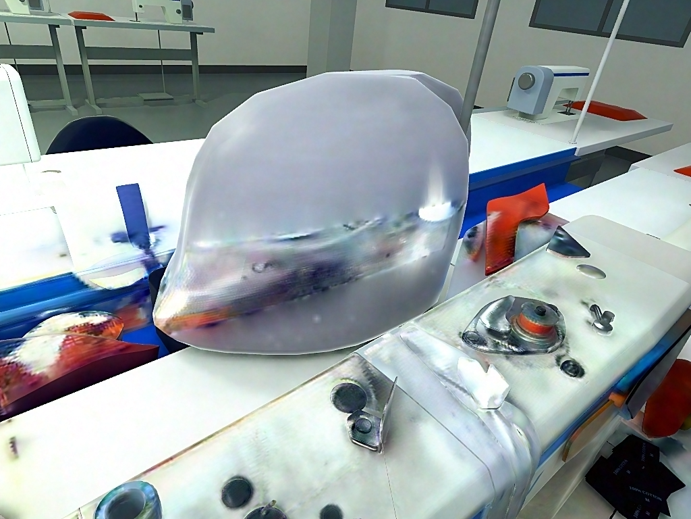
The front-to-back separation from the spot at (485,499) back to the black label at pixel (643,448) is 285mm.
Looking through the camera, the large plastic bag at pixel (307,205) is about 443mm away.
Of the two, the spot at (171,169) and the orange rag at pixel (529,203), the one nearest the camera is the orange rag at pixel (529,203).
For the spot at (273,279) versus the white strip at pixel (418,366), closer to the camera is the white strip at pixel (418,366).
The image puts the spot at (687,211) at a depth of 1144mm.
